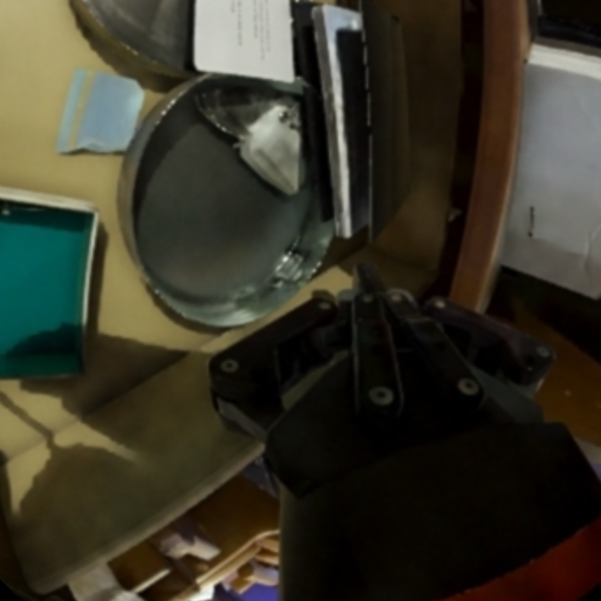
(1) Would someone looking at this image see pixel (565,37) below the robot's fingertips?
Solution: No.
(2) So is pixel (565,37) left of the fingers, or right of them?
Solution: I'm going with right.
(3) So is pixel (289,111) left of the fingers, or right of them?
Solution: I'm going with left.
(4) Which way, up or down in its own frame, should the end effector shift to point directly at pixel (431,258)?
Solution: Move the gripper down.
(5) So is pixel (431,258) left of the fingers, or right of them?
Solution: I'm going with right.
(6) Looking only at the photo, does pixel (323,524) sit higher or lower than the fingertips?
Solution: In the photo, pixel (323,524) appears lower than the fingertips.
